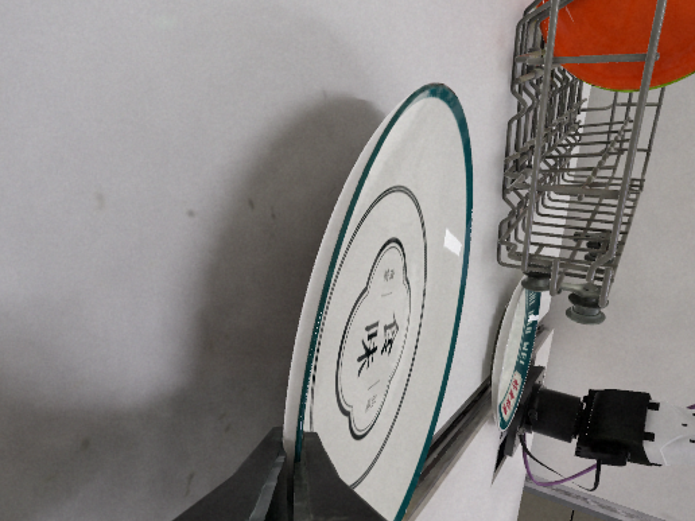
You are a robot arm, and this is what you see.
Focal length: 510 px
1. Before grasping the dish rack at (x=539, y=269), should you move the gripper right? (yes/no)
Yes
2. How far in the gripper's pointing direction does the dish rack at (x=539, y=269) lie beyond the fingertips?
25.5 centimetres
